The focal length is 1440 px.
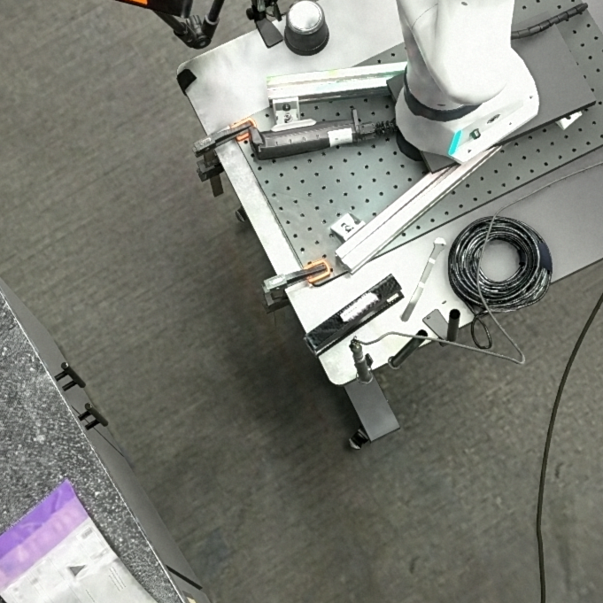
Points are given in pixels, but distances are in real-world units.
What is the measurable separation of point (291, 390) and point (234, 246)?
0.341 m

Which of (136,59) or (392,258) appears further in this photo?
(136,59)

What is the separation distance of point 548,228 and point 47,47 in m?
1.442

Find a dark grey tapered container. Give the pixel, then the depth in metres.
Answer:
[297, 35], 2.296 metres

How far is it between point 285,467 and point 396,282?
2.888 ft

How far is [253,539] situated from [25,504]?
0.905 meters

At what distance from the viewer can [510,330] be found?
9.906 ft

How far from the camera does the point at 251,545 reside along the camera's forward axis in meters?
2.926

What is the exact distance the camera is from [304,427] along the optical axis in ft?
9.790

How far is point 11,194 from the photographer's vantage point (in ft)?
10.314

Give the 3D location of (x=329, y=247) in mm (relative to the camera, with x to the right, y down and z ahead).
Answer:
(44, -85, 2252)

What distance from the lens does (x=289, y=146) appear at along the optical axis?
2.260 m

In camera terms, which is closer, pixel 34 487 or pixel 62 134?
pixel 34 487

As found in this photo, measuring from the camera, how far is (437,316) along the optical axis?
2222 mm

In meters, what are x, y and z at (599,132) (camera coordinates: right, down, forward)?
(0.473, -0.269, 2.282)

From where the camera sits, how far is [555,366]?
2.996 meters

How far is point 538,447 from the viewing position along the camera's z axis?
2.953 meters

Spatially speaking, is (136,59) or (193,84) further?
(136,59)
